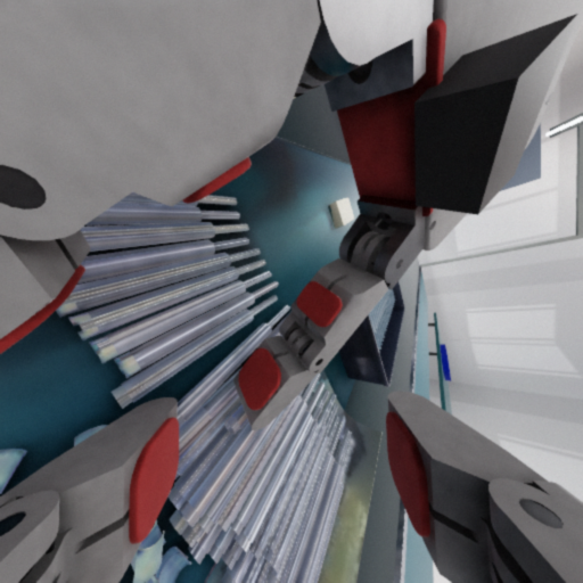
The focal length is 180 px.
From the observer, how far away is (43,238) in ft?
0.10

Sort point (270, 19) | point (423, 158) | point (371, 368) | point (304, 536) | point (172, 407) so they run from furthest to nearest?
1. point (371, 368)
2. point (304, 536)
3. point (172, 407)
4. point (423, 158)
5. point (270, 19)

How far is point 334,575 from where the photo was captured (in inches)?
6.34

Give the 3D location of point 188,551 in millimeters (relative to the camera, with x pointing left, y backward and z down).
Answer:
(64, -113, 161)

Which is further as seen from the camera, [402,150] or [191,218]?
[191,218]

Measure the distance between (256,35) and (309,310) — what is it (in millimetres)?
102

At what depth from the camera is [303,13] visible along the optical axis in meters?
0.04

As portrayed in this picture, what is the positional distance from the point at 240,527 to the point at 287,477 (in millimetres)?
45

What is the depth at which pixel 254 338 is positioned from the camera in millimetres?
160

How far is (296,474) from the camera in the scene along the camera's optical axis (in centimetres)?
15.7

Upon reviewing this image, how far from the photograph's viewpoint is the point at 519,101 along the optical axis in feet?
0.16

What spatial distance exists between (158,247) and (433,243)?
174mm

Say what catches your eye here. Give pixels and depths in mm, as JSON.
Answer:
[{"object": "tube", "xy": [107, 263], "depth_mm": 94}]

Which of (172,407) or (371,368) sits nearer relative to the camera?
(172,407)

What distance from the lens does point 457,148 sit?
6.0 cm

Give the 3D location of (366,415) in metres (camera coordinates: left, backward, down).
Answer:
(-0.148, -0.363, 0.245)

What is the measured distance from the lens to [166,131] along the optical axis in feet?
0.11

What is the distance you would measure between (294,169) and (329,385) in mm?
316
